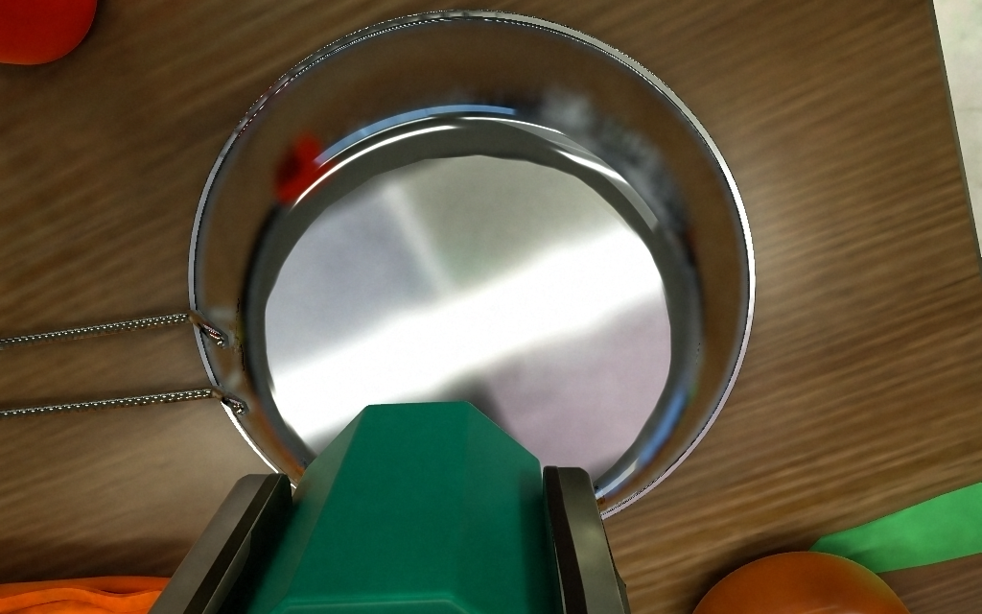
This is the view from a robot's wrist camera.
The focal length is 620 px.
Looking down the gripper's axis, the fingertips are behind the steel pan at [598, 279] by 42 mm.
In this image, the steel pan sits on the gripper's right.
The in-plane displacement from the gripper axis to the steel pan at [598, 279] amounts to 32 mm to the right and 26 mm up.
